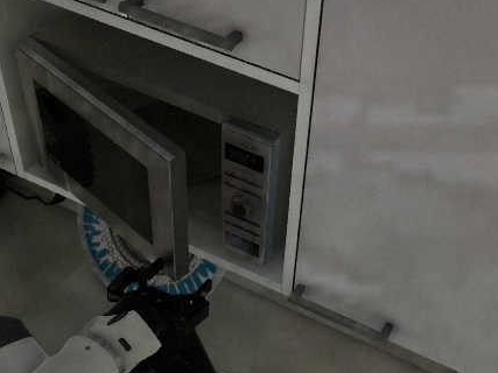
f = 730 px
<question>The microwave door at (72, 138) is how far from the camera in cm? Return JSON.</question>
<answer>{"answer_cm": 119.1}</answer>
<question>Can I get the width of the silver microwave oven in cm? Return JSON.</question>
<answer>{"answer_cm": 9.0}</answer>
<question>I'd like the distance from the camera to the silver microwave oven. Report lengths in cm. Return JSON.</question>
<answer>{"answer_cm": 107.9}</answer>
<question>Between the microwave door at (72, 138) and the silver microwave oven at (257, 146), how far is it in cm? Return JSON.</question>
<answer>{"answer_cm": 33.4}</answer>
